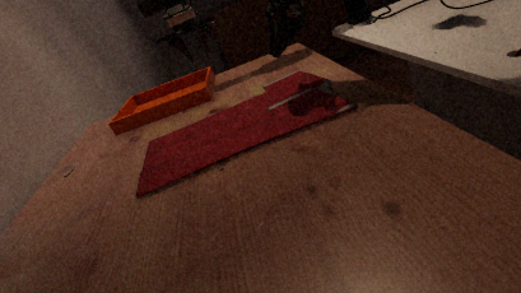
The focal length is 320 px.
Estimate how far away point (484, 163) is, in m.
0.34
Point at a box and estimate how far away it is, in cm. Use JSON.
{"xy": [194, 84], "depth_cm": 102.9}
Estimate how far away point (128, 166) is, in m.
0.66
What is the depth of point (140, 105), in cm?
104.0
